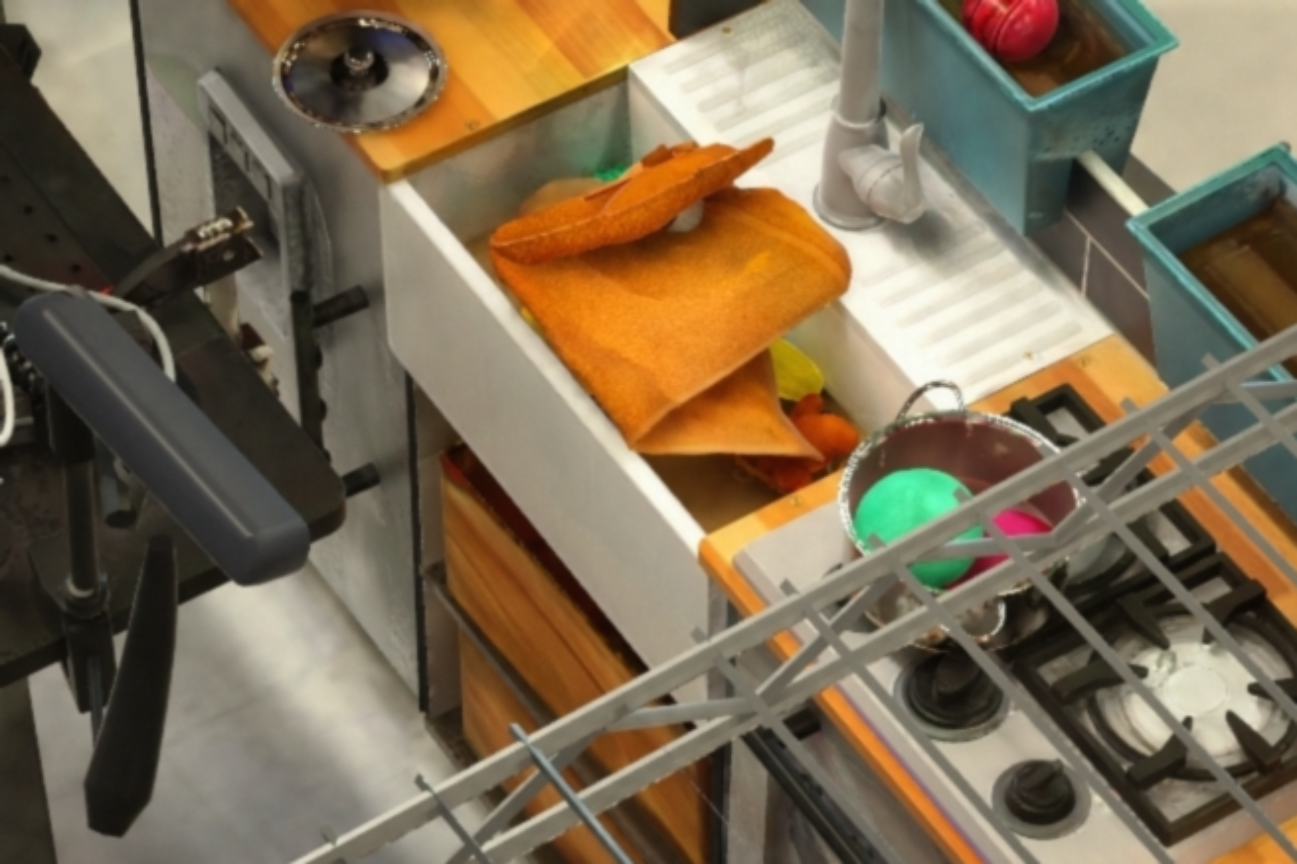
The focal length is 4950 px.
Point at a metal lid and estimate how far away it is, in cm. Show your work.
Pixel: (348, 84)
Endpoints: (272, 71), (446, 71)
Apparent span = 446 - 272 = 174 px
Real span ≈ 10.0 cm
Distance from the camera = focal length * real span / apparent span = 4950 * 10.0 / 174 = 284.5 cm
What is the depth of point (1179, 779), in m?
2.517
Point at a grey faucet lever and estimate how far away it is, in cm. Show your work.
Pixel: (898, 194)
Endpoints: (882, 148), (909, 222)
Apparent span = sqrt((909 - 882)^2 + (222 - 148)^2) = 79 px
Real span ≈ 4.4 cm
Distance from the camera = focal length * real span / apparent span = 4950 * 4.4 / 79 = 275.7 cm
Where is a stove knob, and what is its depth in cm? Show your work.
Pixel: (1038, 785)
Endpoints: (1004, 796), (1075, 790)
Apparent span = sqrt((1075 - 1004)^2 + (796 - 790)^2) = 71 px
Real span ≈ 3.6 cm
Distance from the camera = focal length * real span / apparent span = 4950 * 3.6 / 71 = 251.0 cm
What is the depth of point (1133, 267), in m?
2.696
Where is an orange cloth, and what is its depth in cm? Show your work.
Pixel: (615, 261)
Endpoints: (615, 179), (800, 456)
Apparent span = sqrt((800 - 615)^2 + (456 - 179)^2) = 333 px
Real span ≈ 18.6 cm
Distance from the camera = focal length * real span / apparent span = 4950 * 18.6 / 333 = 276.5 cm
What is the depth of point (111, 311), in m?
2.528
